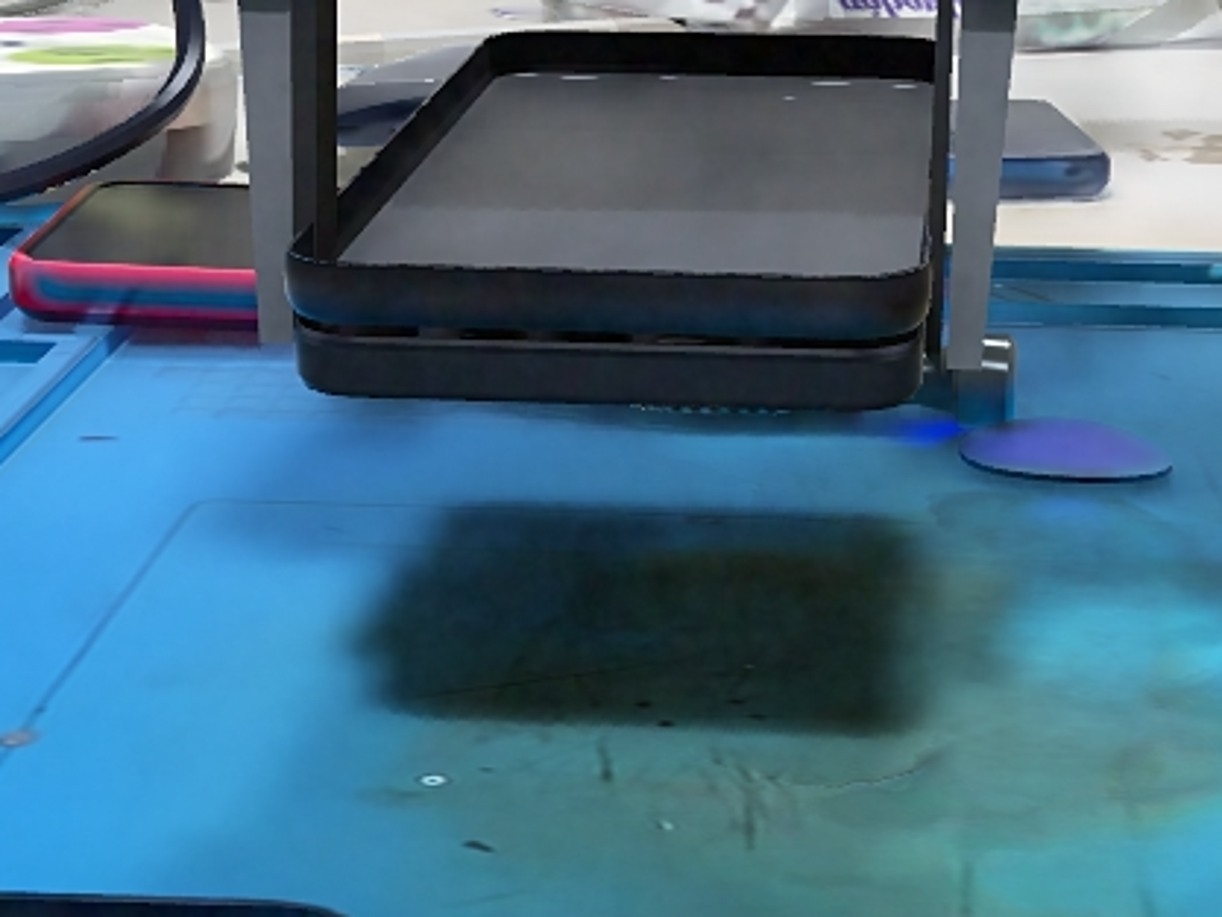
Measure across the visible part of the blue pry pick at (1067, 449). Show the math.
Physical size ≈ 3.4 cm
Edge pixels: (958, 449), (1163, 449)
Size in pixels = 1163 − 958 = 205 px
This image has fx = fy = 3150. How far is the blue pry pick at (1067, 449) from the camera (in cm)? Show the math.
Distance = focal length × physical size / size in pixels = 3150 × 3.4 / 205 = 52.2 cm
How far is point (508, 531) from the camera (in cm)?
48.2
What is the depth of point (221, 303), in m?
0.582
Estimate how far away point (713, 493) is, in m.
0.501
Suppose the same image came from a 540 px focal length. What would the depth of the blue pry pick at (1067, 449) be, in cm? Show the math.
Distance = focal length × physical size / size in pixels = 540 × 3.4 / 205 = 9.0 cm
